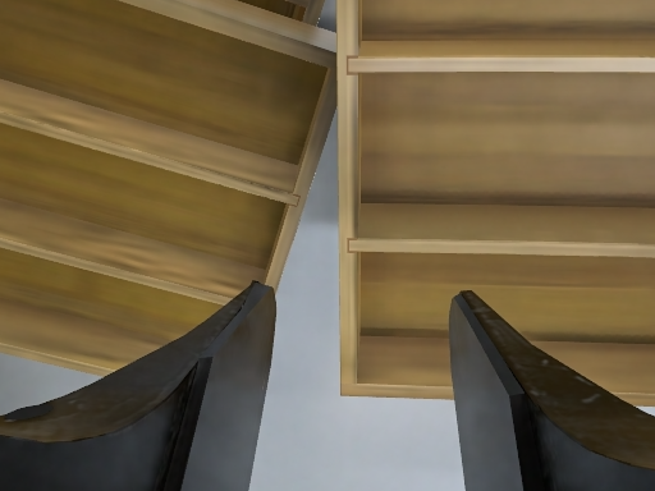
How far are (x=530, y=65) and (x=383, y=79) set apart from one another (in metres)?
0.060

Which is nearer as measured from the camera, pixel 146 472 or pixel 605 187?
pixel 146 472

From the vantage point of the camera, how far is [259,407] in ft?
0.438

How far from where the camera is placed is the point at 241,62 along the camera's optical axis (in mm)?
285

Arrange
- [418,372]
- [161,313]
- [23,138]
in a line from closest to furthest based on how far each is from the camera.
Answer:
[418,372], [23,138], [161,313]

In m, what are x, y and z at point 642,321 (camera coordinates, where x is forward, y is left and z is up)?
(0.273, -0.144, -0.035)

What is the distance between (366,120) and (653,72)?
0.339 feet

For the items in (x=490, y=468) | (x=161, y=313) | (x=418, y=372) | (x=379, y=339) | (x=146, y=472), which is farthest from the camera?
(x=161, y=313)

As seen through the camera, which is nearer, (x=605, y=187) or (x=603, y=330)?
(x=605, y=187)

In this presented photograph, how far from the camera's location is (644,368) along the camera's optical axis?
263mm

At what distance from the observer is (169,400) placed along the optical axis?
83 mm

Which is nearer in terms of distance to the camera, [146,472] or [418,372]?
[146,472]

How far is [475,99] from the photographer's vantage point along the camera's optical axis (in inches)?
9.17

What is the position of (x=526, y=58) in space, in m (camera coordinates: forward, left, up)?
(0.192, -0.065, 0.061)

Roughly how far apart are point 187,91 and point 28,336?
6.58 inches

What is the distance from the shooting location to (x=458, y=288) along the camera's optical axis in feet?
0.895

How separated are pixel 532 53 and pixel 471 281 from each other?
0.110 meters

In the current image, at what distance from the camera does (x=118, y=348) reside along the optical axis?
1.167 ft

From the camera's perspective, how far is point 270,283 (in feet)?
1.012

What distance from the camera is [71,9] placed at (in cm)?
27.6

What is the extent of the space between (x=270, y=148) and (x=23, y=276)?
0.547 feet

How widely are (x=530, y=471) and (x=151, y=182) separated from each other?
275mm

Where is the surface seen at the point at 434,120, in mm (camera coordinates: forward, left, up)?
(238, -43, 50)
